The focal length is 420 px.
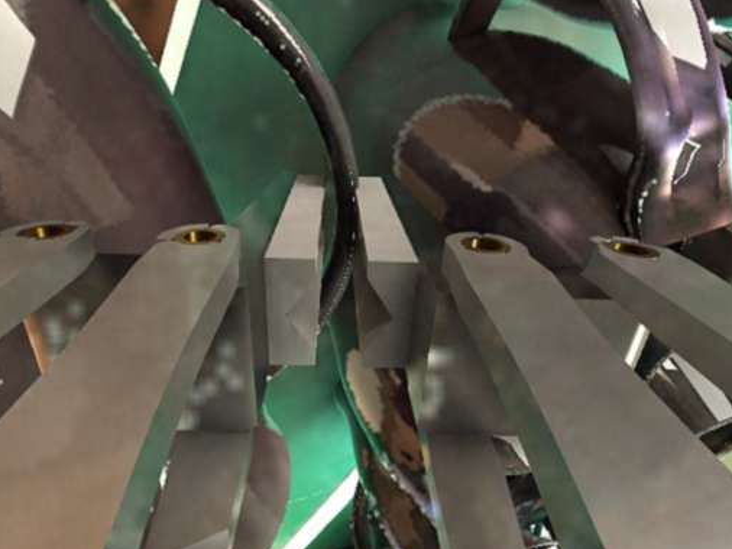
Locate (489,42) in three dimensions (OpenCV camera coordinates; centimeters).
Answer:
(4.9, -9.3, 17.6)

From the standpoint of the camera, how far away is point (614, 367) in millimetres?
31

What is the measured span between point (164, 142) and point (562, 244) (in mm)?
110

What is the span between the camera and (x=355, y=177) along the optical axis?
10.2 centimetres

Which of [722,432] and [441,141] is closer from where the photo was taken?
[441,141]

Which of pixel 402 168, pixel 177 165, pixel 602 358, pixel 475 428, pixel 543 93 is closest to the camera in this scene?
pixel 602 358

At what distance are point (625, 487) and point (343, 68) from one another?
0.845ft

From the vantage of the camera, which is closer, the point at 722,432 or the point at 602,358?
the point at 602,358

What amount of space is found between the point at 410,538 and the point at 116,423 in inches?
13.60

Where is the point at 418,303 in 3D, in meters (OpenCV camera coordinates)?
(0.008, 0.004, 0.062)

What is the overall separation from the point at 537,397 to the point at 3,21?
101mm

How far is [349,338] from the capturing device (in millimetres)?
270

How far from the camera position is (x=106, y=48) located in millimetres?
88

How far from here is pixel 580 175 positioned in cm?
12.8

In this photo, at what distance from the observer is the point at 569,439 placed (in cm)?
2.4

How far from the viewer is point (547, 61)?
0.518 feet

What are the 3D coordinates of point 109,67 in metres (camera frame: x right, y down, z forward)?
(-0.054, -0.043, 0.087)

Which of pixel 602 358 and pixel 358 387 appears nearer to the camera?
pixel 602 358

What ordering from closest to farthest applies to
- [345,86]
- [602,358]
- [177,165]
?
[602,358] → [177,165] → [345,86]

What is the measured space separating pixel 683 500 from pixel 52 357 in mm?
62

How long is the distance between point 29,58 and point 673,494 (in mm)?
104

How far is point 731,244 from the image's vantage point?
13.9 cm

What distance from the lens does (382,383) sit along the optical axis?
236 mm
